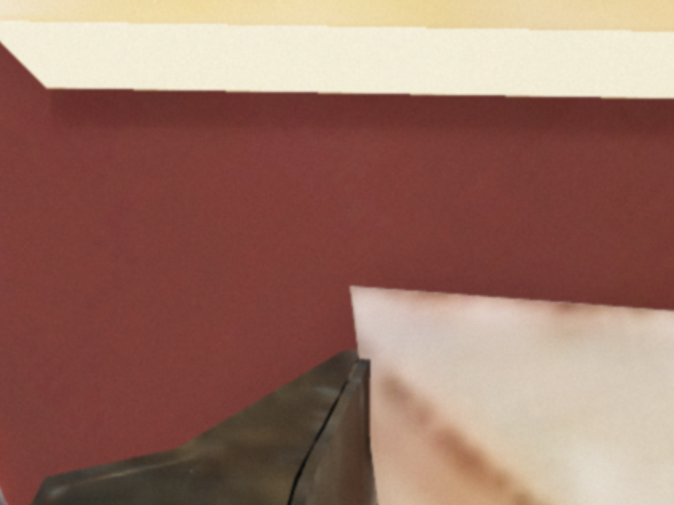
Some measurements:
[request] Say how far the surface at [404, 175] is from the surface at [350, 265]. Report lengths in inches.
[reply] 0.3
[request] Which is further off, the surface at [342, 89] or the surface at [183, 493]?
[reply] surface at [342, 89]
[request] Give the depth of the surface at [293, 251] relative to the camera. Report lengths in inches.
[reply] 5.6
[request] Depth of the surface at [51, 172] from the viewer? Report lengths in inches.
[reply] 5.8
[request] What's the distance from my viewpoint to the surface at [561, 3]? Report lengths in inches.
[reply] 5.0
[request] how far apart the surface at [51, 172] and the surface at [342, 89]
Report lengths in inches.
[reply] 0.8
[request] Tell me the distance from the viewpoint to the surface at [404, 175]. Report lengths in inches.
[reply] 5.6
